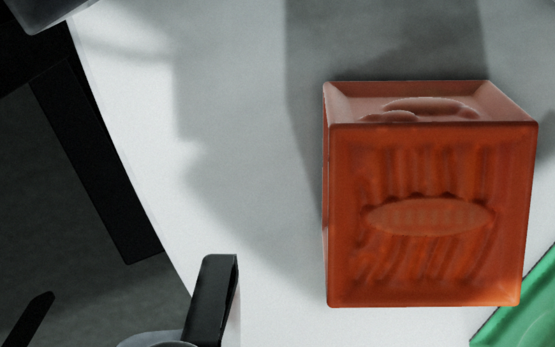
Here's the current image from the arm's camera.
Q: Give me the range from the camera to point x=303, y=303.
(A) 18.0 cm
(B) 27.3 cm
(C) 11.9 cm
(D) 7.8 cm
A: B
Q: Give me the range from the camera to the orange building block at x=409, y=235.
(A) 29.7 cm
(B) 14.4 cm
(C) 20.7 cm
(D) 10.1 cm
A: C
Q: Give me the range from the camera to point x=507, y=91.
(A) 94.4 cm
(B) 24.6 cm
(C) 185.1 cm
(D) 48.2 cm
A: B
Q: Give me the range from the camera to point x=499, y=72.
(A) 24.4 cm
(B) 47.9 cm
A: A
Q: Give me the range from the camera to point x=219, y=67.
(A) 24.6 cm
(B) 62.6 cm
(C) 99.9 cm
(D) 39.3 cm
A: A
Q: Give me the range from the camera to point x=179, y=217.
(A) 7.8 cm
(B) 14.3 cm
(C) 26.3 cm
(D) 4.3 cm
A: C
